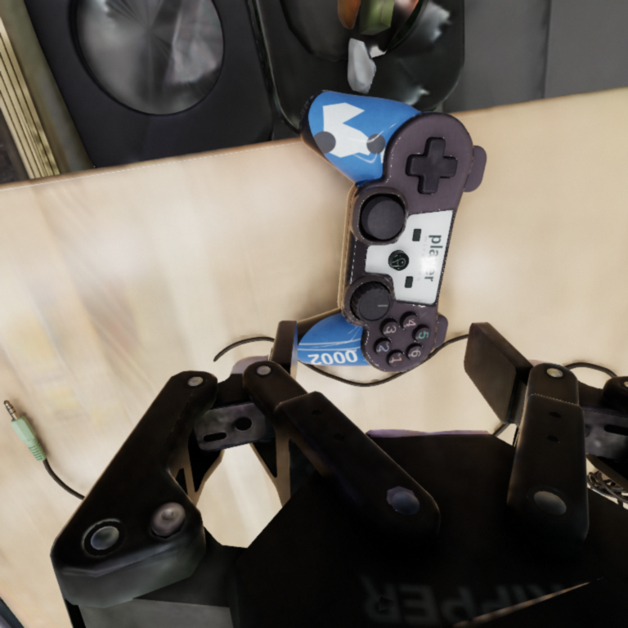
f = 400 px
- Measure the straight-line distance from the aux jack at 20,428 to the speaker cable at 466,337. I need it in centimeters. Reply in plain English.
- Looks like 30.6 cm.
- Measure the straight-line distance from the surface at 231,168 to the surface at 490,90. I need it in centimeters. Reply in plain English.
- Looks like 120.5 cm.
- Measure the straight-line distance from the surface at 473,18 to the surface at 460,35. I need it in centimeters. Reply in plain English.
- Looks like 60.9 cm.
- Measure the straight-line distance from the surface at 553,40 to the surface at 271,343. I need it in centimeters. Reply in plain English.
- Looks like 134.4 cm.
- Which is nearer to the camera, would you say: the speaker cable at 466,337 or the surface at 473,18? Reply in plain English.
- The speaker cable at 466,337 is in front.
